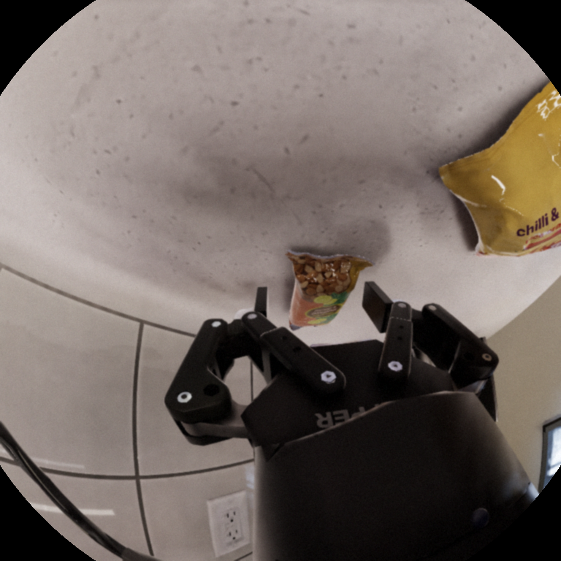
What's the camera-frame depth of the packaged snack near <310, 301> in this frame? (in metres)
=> approximately 0.15 m
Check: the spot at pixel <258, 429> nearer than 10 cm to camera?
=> yes
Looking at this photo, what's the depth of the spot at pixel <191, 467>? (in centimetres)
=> approximately 22 cm
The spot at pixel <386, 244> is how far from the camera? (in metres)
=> approximately 0.14 m
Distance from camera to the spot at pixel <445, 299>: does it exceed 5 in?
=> yes
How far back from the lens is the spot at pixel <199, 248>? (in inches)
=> approximately 5 in
